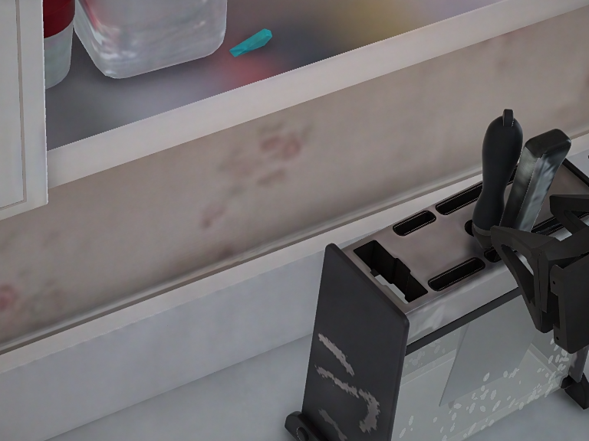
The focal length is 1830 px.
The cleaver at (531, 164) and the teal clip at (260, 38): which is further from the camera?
the cleaver
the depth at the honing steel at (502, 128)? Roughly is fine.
120 centimeters
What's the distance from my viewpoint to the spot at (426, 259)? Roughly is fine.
125 centimeters
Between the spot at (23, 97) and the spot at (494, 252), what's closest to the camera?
the spot at (23, 97)
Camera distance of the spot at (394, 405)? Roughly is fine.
127 centimeters
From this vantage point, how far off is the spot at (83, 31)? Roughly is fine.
88 centimeters
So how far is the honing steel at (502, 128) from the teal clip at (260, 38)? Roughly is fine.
33 centimeters
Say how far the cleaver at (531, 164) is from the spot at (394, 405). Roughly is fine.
20 centimeters
